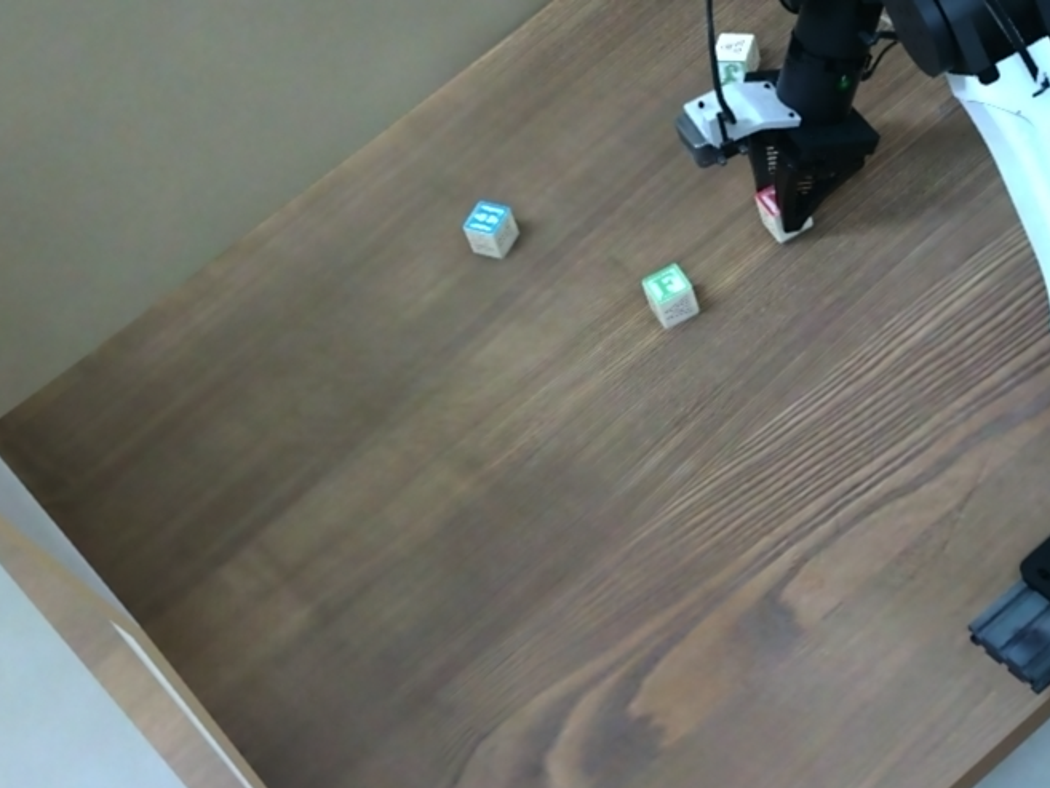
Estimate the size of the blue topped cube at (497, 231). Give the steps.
Real span ≈ 4.6 cm
Endpoints: (465, 223), (517, 236)
Apparent span = √((517 − 465)² + (236 − 223)²) = 54 px
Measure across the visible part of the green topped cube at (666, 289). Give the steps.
Real span ≈ 4.2 cm
Endpoints: (658, 272), (683, 321)
Apparent span = √((683 − 658)² + (321 − 272)²) = 55 px
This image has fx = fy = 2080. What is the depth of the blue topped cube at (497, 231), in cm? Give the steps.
Distance = focal length × real span ÷ apparent span = 2080 × 4.6 ÷ 54 = 177.2 cm
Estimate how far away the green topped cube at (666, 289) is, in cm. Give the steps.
Distance = focal length × real span ÷ apparent span = 2080 × 4.2 ÷ 55 = 158.8 cm
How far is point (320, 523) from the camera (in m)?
1.589
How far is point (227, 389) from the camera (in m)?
1.702
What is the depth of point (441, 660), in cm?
148.0
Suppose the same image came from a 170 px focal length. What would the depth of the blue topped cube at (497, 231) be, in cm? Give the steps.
Distance = focal length × real span ÷ apparent span = 170 × 4.6 ÷ 54 = 14.5 cm
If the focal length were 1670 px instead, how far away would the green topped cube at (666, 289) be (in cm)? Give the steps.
Distance = focal length × real span ÷ apparent span = 1670 × 4.2 ÷ 55 = 127.5 cm
